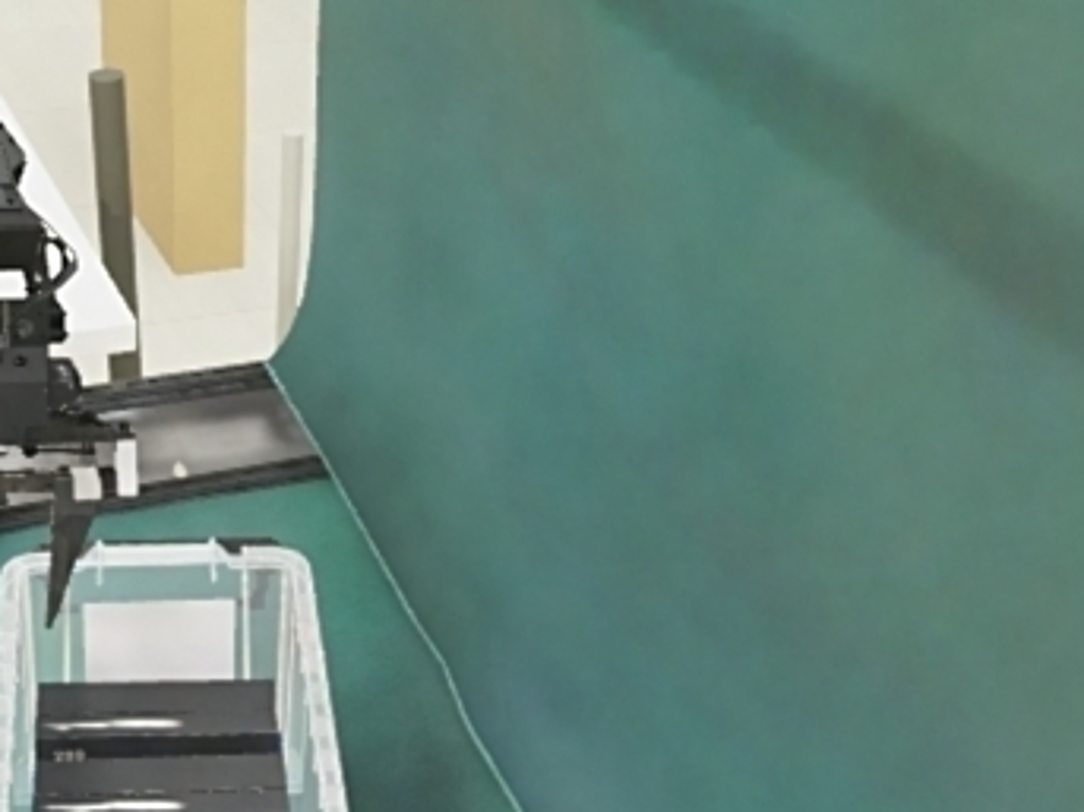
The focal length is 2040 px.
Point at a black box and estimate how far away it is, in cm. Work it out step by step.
Pixel: (90, 781)
Edges: (35, 779), (286, 771)
Size in pixels = √((286 - 35)² + (779 - 771)²) = 251 px
Actual size ≈ 14.2 cm
Depth = focal length · actual size / size in pixels = 2040 · 14.2 / 251 = 115.4 cm
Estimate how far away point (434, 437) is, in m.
1.51
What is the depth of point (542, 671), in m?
1.35
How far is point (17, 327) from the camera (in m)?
1.12
